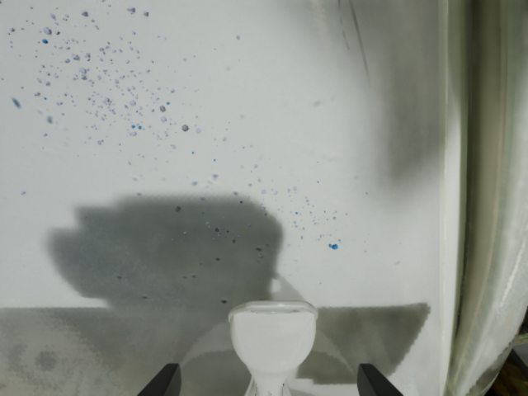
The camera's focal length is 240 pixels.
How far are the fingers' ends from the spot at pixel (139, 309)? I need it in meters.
about 0.061 m

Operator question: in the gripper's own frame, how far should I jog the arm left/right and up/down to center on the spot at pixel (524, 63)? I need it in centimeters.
right: 7.2 cm, then up: 10.2 cm

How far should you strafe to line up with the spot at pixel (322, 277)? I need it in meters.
right: 0.021 m

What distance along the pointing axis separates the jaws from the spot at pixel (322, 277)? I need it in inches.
about 0.6 in

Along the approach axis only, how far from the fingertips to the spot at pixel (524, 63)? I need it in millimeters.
about 7 mm

